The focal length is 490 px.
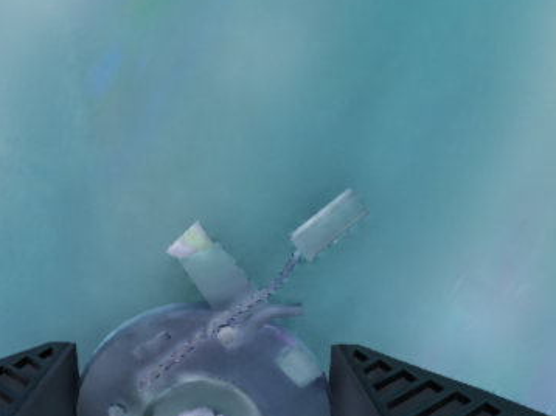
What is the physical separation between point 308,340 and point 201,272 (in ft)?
0.151

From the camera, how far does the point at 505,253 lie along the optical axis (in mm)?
108

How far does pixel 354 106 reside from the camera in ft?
0.327

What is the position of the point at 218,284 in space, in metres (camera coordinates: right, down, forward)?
(-0.008, 0.011, 0.068)

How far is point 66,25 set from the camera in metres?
0.091

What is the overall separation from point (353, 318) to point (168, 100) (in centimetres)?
6.2

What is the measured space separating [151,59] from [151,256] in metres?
0.041

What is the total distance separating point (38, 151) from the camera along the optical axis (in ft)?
0.308

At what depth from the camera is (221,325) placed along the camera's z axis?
67 mm

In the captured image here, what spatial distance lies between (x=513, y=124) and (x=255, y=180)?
0.062 metres

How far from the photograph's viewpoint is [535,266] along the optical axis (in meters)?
0.109

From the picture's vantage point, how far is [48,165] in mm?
94

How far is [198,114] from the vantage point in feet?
0.317

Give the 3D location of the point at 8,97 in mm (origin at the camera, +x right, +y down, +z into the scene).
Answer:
(-58, -23, 92)

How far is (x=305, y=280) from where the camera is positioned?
0.103m

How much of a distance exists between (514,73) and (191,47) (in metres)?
0.075

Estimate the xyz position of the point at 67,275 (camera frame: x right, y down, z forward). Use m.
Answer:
(-0.045, 0.015, 0.098)

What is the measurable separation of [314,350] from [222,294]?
0.045 metres
